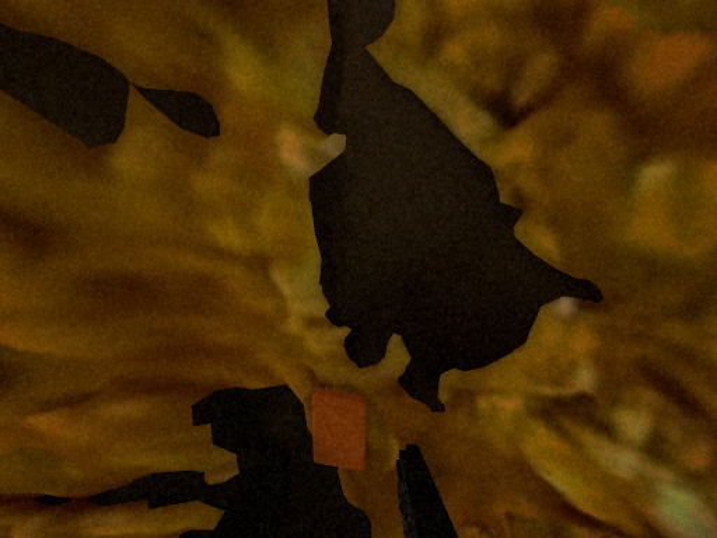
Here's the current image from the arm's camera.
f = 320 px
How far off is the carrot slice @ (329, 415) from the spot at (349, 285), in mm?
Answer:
47
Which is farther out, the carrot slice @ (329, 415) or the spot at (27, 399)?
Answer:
carrot slice @ (329, 415)
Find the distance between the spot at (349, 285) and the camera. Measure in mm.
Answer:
126
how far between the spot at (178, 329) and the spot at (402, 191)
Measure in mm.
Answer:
82
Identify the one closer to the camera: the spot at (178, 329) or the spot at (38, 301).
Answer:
spot at (38, 301)
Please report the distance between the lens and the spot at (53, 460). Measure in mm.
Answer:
84
